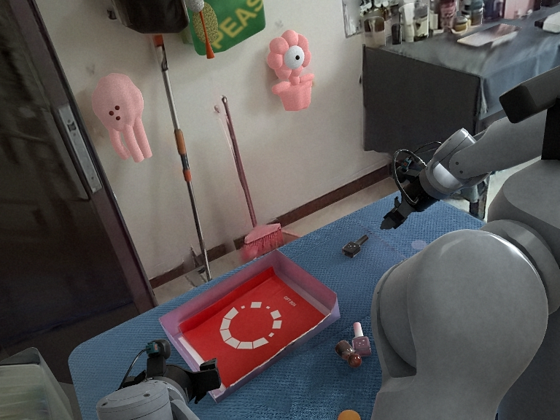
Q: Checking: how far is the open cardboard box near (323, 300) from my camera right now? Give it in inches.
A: 46.1
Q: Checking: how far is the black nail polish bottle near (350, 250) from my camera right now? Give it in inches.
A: 50.9
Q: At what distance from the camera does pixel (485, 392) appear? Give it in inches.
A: 15.4
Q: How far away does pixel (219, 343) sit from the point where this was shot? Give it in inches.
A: 44.5
